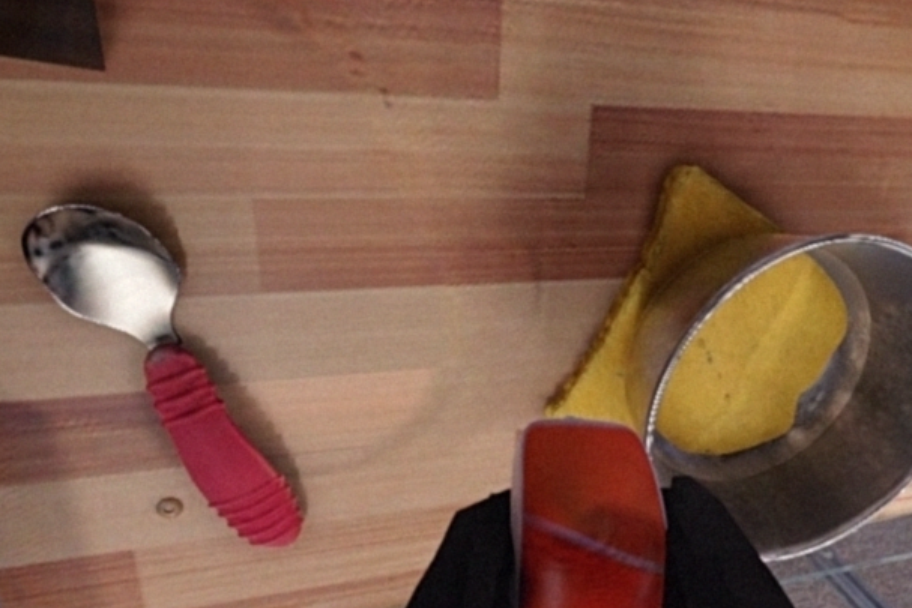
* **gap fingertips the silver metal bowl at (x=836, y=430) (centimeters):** 15.8
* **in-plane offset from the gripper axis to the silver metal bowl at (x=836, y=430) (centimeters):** 10.9 to the right / 4.4 down
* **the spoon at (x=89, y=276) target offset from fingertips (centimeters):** 13.3 to the left / 3.6 up / 5.9 forward
